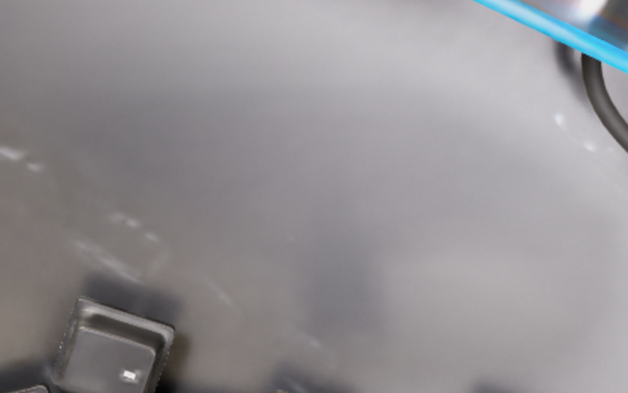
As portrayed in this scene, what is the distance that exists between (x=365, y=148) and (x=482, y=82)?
0.022m

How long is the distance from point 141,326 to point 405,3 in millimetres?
71

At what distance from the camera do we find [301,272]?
0.740ft

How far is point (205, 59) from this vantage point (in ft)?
0.699

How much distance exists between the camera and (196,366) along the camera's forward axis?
0.232 metres

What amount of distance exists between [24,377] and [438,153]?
85mm

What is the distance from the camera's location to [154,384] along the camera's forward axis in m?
0.226

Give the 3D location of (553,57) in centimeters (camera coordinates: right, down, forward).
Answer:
(4.0, -2.3, 21.3)

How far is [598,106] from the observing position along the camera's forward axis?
20.1cm

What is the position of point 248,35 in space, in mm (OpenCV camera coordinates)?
(-11, -26, 212)

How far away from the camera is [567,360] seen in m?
0.232

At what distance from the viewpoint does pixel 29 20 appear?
0.211 meters

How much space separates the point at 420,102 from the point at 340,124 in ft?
0.046

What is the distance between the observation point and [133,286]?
0.743 ft

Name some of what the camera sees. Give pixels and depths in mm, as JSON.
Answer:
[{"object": "black keyboard cord", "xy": [603, 103], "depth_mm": 201}]
